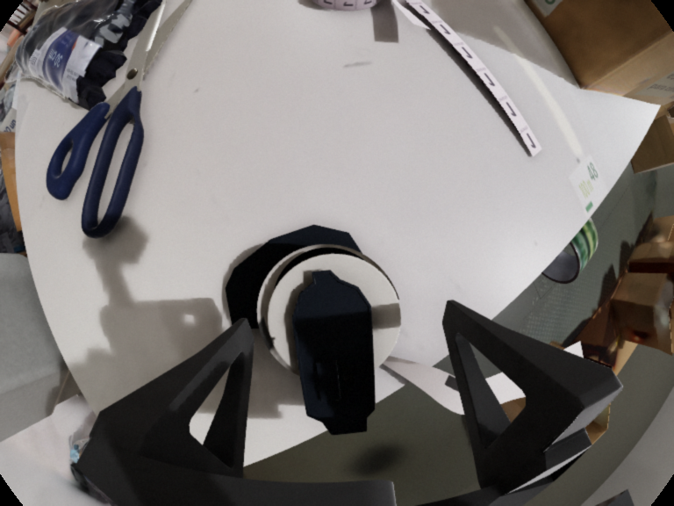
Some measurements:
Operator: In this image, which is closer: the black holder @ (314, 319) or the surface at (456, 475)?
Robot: The black holder @ (314, 319).
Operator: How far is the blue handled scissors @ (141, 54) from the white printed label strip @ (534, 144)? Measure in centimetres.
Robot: Around 31.4 cm.
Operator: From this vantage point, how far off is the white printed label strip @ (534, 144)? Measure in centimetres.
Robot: Around 15.3 cm.
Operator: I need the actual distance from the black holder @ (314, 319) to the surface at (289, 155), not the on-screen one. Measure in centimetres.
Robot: Around 9.6 cm.
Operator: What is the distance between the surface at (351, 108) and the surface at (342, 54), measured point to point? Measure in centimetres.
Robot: Around 4.6 cm.
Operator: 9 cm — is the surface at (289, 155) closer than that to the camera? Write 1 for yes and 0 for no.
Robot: 0
